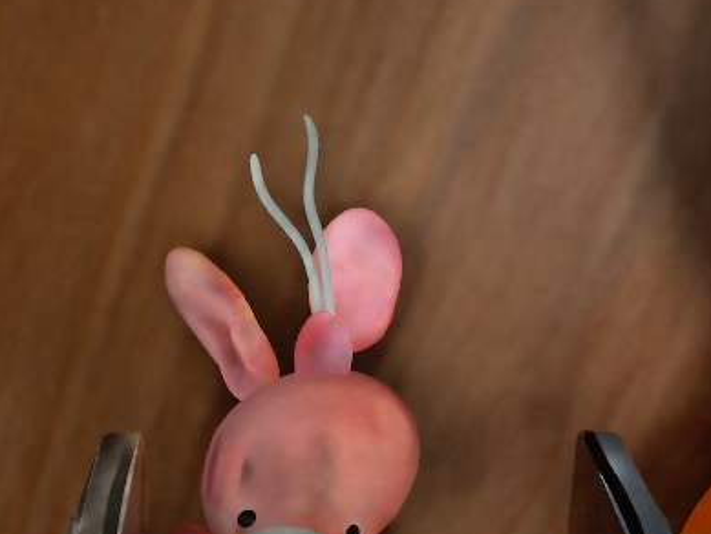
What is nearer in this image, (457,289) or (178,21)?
(178,21)

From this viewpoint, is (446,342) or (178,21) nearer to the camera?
(178,21)

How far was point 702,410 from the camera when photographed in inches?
7.84

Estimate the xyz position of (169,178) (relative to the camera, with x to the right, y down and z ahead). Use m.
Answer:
(-0.030, -0.014, 0.174)

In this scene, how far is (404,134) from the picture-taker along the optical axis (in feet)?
0.572

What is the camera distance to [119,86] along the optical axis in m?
0.168

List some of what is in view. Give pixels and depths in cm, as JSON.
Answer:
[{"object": "pink toy", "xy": [265, 487], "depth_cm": 16.6}]

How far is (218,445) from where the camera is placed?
0.173m

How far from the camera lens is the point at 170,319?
184mm

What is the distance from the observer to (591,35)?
170 millimetres

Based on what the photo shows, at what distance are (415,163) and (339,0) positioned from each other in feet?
0.094

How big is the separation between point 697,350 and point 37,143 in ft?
0.378

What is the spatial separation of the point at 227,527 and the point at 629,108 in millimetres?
89

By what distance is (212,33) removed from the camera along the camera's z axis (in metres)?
0.166

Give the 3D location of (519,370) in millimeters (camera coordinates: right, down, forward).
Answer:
(28, 18, 193)

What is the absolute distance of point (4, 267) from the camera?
178 millimetres

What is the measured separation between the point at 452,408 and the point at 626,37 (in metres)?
0.069
